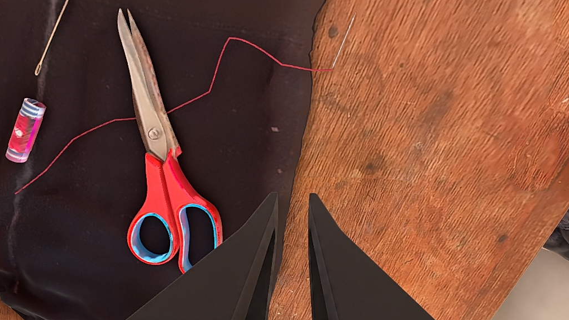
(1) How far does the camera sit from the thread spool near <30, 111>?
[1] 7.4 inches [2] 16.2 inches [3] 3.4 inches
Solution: [1] 7.4 inches
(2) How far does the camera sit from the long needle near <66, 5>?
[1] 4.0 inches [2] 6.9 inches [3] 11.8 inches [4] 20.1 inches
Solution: [2] 6.9 inches
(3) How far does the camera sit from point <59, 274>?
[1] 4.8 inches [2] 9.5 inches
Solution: [2] 9.5 inches
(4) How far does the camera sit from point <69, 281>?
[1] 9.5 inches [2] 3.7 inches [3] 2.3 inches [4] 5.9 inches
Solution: [1] 9.5 inches
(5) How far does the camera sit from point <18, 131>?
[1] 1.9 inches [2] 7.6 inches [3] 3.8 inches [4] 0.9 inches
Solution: [2] 7.6 inches
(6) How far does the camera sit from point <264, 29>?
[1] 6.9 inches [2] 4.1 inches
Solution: [1] 6.9 inches
